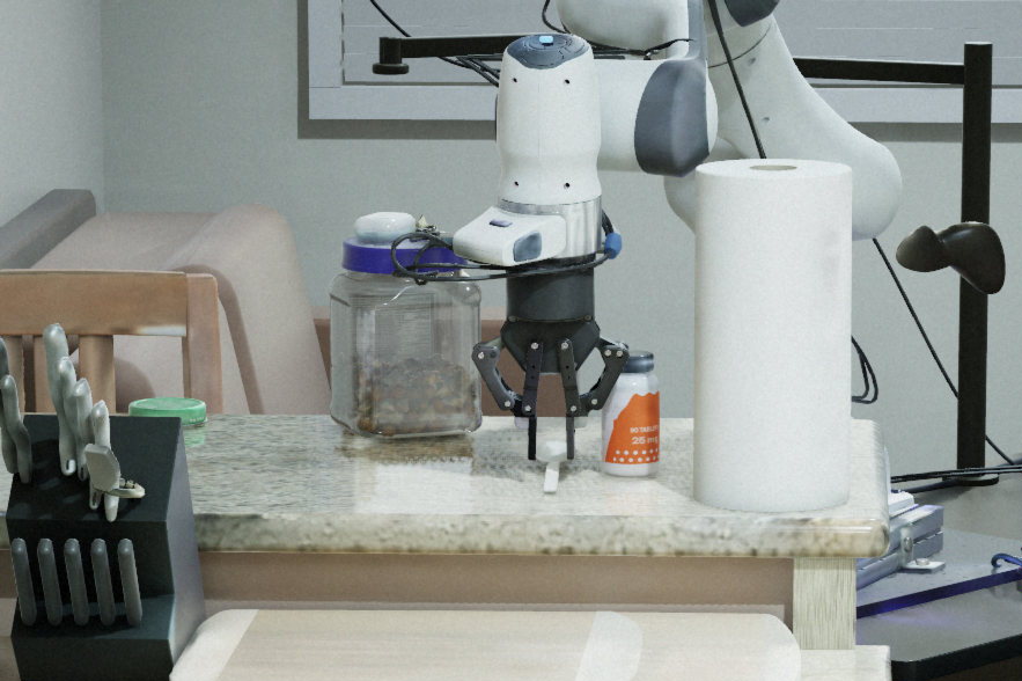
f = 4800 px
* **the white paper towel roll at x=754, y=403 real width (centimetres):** 13
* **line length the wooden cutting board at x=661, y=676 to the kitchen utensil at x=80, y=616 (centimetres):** 46
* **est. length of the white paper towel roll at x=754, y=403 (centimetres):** 30
